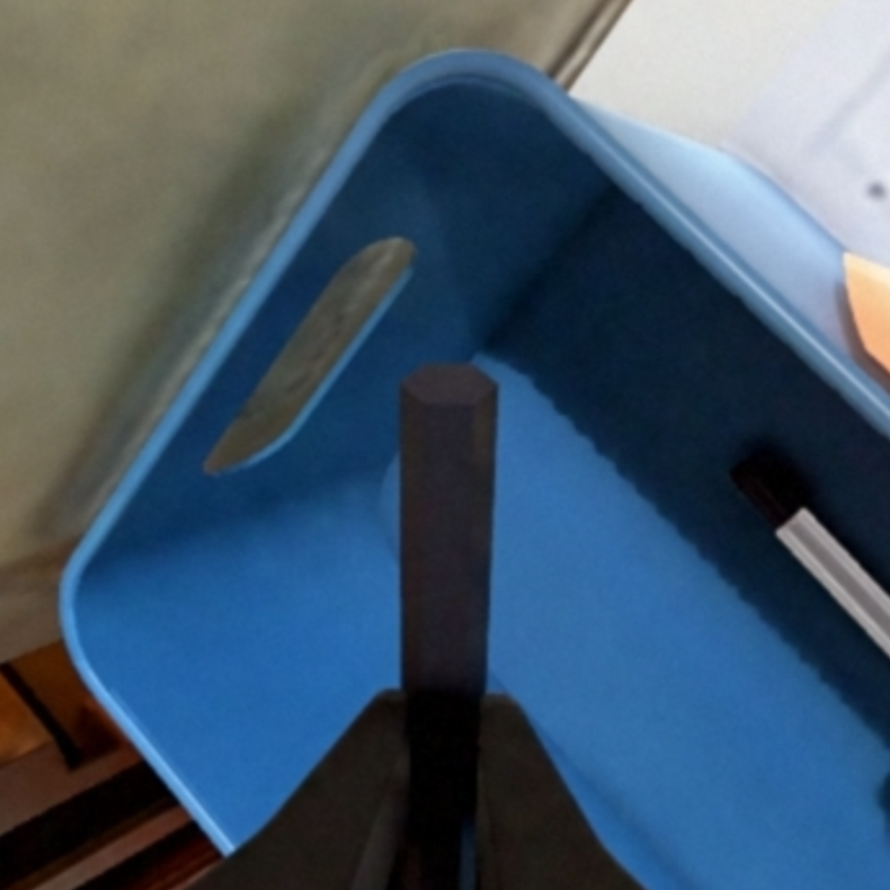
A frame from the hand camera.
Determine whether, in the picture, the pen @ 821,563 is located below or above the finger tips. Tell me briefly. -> In the picture, the pen @ 821,563 is above the finger tips.
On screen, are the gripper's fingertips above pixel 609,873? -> Yes.
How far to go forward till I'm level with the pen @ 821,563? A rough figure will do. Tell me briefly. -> Around 13 cm forward.
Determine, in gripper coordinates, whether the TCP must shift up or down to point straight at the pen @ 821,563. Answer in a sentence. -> Move the gripper down.
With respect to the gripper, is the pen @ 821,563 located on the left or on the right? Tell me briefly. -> From what I can see, right.
